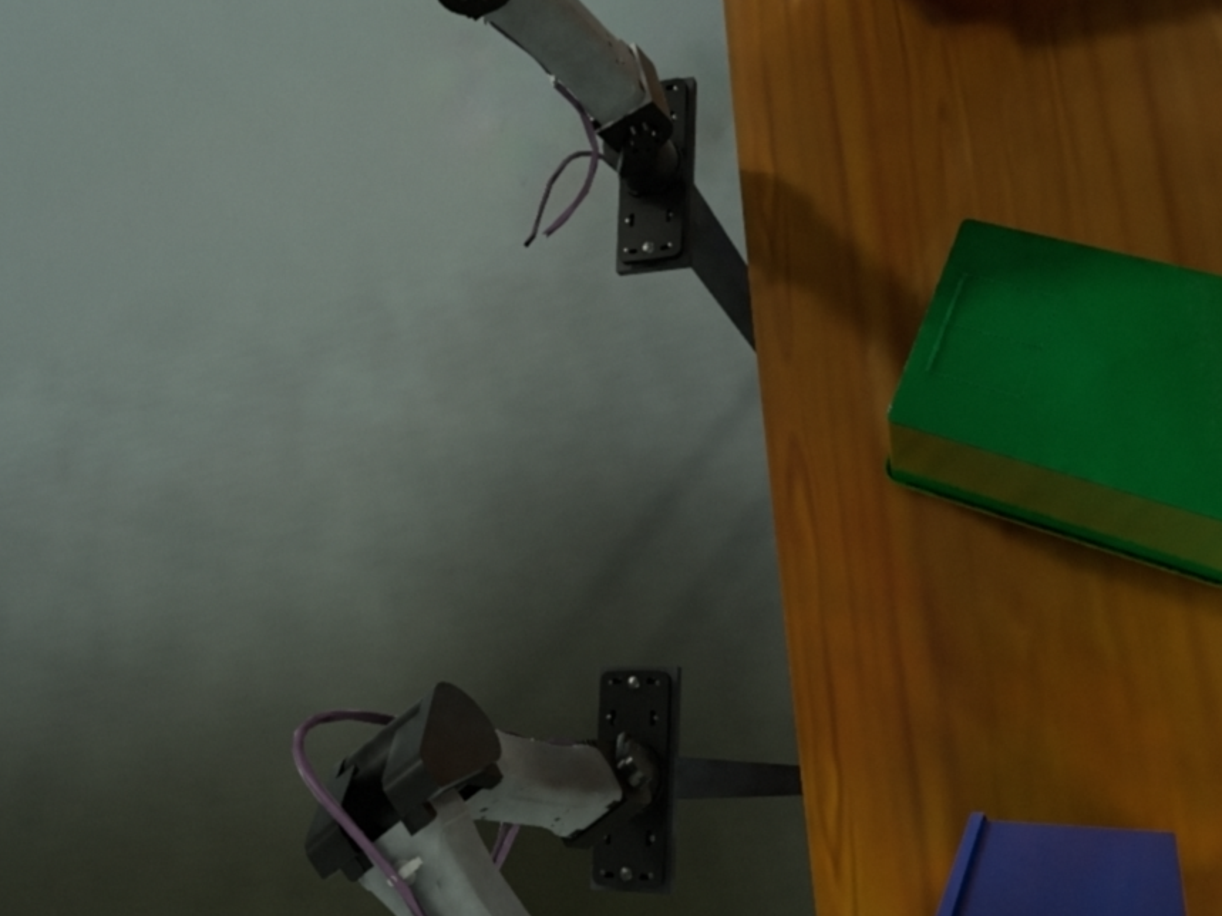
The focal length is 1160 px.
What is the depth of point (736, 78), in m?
1.206
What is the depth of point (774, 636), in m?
2.013
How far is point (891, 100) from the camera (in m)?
1.147
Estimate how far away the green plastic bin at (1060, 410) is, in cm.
97.8
